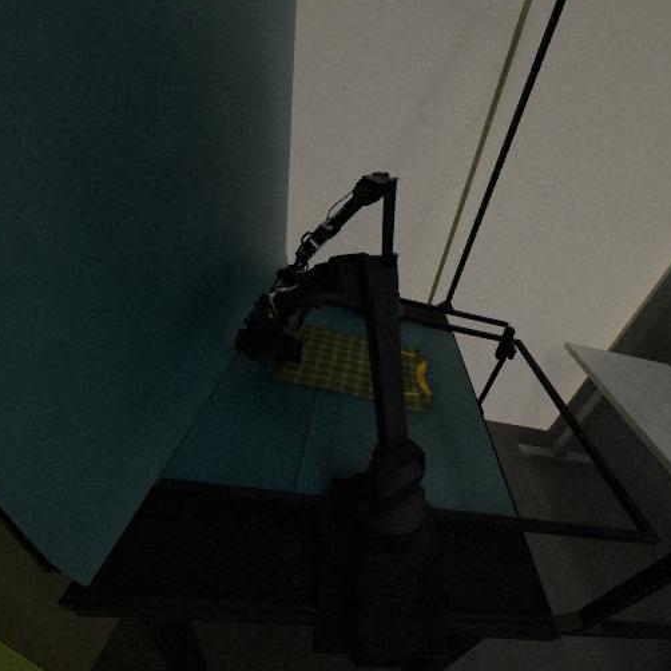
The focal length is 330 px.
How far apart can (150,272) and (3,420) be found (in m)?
0.267

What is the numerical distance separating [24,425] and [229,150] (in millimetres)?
626

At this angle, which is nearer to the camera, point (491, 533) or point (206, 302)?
point (491, 533)

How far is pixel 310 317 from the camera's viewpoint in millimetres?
1207

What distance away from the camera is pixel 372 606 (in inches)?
14.42

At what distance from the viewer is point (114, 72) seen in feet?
1.525

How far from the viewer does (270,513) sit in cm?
55.8

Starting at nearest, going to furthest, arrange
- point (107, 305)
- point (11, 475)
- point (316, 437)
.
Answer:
point (11, 475), point (107, 305), point (316, 437)

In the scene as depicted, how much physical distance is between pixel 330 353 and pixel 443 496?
0.535 meters

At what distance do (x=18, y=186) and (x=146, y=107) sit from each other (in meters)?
0.225

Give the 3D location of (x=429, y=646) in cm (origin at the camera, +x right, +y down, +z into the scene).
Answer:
(12.9, 42.3, 36.2)

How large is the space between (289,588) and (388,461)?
251 millimetres

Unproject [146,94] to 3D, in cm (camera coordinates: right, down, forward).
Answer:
(-21.6, -28.2, 52.2)

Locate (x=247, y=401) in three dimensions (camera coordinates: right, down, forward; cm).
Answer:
(-18.5, 16.9, 79.7)

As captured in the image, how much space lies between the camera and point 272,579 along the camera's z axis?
0.464 meters

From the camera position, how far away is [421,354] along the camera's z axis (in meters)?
1.081

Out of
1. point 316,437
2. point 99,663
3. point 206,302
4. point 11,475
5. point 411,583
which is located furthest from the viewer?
point 99,663

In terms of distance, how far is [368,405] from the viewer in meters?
0.830

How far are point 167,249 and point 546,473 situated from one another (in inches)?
77.98

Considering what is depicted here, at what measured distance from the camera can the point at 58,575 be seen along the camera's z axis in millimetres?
739

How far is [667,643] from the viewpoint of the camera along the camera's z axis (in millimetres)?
877

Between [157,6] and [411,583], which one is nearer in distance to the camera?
[411,583]
